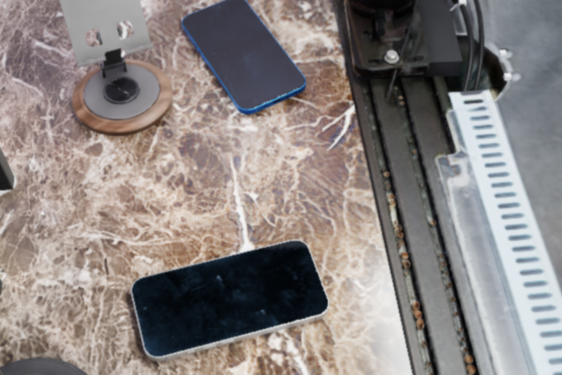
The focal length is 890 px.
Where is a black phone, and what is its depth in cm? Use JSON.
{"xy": [278, 292], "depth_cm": 69.7}
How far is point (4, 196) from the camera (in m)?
0.78
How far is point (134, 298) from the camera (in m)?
0.69
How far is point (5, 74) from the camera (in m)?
0.88
